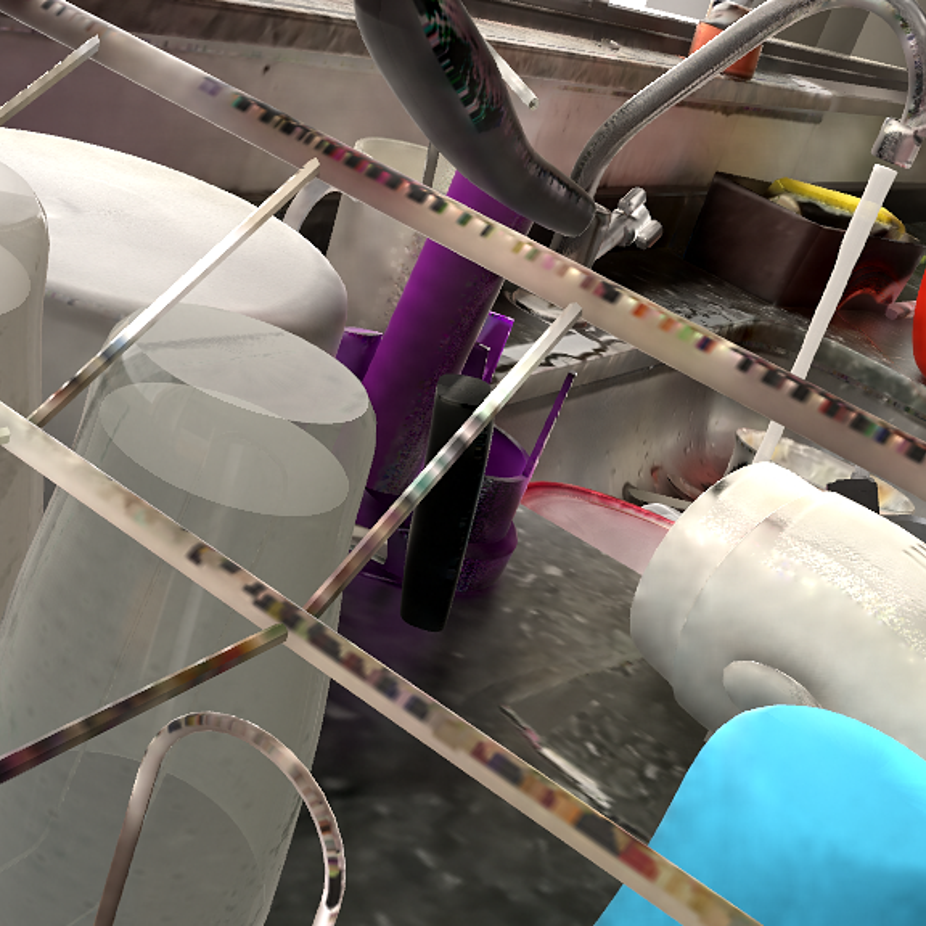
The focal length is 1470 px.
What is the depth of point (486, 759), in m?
0.12
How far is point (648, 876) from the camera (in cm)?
11.6
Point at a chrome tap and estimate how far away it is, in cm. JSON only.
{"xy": [917, 49], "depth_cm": 77.6}
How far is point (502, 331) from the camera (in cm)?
56.6
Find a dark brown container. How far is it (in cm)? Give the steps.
Position in the image: (801, 270)
Opposite edges: (741, 289), (782, 206)
Span in the image = sqrt((782 - 741)**2 + (289 - 206)**2) = 93 px
Physical span ~ 7.2 cm
Depth = focal length * physical span / span in the image = 1470 * 7.2 / 93 = 113.8 cm
